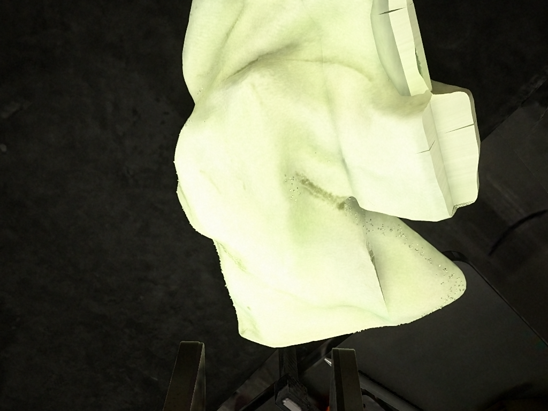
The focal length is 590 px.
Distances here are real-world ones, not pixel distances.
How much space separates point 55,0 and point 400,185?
0.745ft

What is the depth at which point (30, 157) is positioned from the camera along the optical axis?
0.380m

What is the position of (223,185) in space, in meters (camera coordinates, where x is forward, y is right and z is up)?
(0.349, -0.030, 0.012)

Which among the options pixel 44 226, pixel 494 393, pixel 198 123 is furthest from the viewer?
pixel 494 393

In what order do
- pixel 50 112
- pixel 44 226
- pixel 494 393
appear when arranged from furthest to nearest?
pixel 494 393 → pixel 44 226 → pixel 50 112

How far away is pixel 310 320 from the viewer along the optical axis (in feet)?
1.346

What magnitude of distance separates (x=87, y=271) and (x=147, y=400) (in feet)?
0.379

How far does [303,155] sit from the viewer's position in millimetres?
340

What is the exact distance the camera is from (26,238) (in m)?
0.401

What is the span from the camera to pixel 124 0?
0.340 meters

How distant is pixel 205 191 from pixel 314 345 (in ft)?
1.008

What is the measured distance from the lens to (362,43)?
0.323 m

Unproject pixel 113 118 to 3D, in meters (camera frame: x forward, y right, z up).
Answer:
(0.369, -0.101, 0.055)

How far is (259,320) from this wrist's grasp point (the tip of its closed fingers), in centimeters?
23.9

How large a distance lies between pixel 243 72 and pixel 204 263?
145mm

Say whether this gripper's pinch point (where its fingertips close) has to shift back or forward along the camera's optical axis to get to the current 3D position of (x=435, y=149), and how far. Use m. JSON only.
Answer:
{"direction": "forward", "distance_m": 0.139}

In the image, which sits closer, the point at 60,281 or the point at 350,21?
the point at 350,21

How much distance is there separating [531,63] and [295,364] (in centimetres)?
34.0

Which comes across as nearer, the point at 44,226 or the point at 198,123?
the point at 198,123

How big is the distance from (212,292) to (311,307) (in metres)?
0.073

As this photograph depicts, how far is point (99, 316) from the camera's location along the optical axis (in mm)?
426

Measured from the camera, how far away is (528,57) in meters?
0.354

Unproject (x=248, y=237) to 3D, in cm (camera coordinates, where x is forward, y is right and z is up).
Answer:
(36.1, -1.6, -2.0)

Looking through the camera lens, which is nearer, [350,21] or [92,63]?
[350,21]

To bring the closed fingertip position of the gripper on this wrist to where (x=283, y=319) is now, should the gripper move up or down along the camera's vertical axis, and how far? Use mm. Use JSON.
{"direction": "down", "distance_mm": 31}

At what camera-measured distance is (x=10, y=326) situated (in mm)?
429

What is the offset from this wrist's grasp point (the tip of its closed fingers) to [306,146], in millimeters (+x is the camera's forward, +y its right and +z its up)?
(166, 21, 82)
